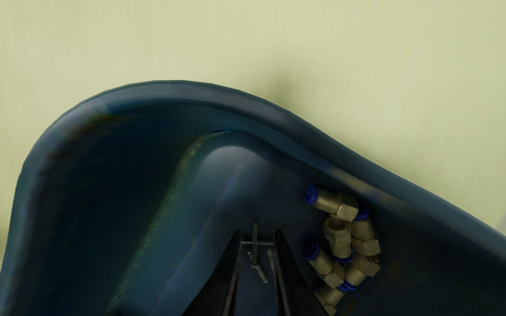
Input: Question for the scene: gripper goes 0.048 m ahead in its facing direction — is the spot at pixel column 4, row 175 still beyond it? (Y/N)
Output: N
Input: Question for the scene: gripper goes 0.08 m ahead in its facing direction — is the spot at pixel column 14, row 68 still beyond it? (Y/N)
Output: N
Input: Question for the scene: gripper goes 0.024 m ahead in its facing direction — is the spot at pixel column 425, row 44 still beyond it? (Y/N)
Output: Y
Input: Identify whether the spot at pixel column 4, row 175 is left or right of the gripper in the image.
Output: Left, as far as I can tell.
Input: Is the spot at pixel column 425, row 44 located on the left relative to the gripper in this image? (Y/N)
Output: N
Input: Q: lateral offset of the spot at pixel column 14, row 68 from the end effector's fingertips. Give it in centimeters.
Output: For the spot at pixel column 14, row 68: 15.1 cm to the left.
